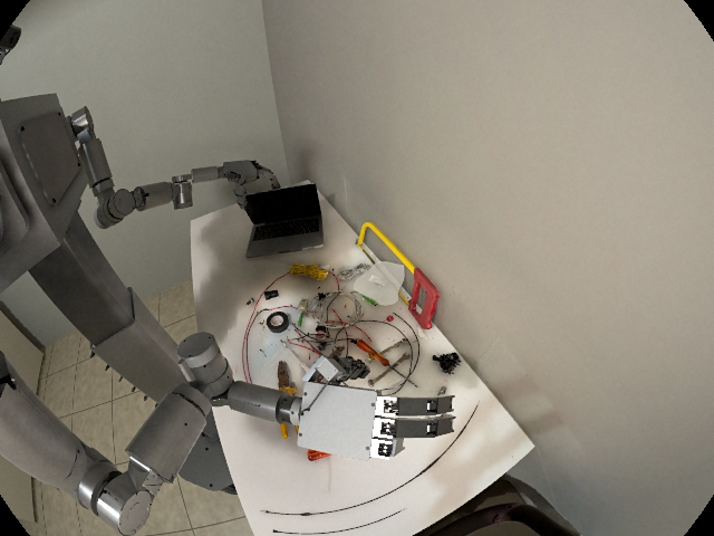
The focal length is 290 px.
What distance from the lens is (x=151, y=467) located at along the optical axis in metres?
0.222

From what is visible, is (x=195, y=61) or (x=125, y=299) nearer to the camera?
(x=125, y=299)

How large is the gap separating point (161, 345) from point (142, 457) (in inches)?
16.16

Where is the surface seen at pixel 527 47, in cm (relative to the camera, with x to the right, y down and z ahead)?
(22.9, -29.7, 26.5)

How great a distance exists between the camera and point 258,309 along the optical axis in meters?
0.878

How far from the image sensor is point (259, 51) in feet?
4.351

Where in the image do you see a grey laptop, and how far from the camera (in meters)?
(280,213), 1.164 meters

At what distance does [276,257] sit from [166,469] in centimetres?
86.9

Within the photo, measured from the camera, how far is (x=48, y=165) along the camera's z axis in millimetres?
241

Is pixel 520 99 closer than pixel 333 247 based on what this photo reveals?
Yes

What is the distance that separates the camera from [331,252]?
1.054 metres

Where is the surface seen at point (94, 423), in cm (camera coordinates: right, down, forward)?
(-170.6, 101.1, 114.3)

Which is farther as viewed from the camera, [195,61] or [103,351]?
[195,61]

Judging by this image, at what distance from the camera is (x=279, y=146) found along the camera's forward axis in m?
1.794

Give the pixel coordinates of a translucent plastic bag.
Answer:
(386, 292)

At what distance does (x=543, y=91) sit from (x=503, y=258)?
29.8 cm

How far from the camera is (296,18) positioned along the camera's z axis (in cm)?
84.2

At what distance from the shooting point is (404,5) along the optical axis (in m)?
0.404

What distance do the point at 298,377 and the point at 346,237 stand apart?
583 millimetres
